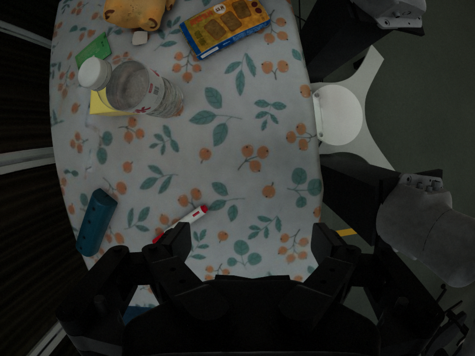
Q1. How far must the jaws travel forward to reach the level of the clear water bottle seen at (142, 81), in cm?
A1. 7.3 centimetres

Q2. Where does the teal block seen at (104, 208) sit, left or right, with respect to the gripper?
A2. Left

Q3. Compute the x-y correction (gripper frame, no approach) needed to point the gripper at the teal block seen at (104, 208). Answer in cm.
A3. 28.6 centimetres left and 6.1 centimetres down

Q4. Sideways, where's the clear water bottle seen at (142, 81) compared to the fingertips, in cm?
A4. 11.8 centimetres left

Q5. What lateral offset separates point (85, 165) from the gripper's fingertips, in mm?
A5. 358 millimetres left

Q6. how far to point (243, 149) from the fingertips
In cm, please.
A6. 24.2 centimetres

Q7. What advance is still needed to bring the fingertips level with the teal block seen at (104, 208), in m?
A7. 0.198 metres

